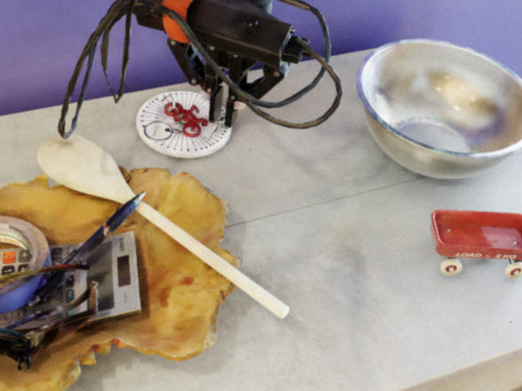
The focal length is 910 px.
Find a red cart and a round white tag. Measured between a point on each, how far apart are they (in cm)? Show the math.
Red cart: pixel (485, 239), depth ≈ 88.5 cm
Round white tag: pixel (161, 129), depth ≈ 96.8 cm
Gap in the image plane ≈ 34.4 cm
Depth gap = 96.8 - 88.5 = 8.3 cm
Straight-line distance = sqrt(gap in the image plane^2 + depth gap^2) = sqrt(34.4^2 + 8.3^2) = 35.4 cm
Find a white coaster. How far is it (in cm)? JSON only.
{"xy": [151, 108], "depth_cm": 99.2}
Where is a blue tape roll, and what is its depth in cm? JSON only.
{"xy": [31, 243], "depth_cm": 77.8}
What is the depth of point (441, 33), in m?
1.223
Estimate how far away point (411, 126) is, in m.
1.034
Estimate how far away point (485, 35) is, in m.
1.271
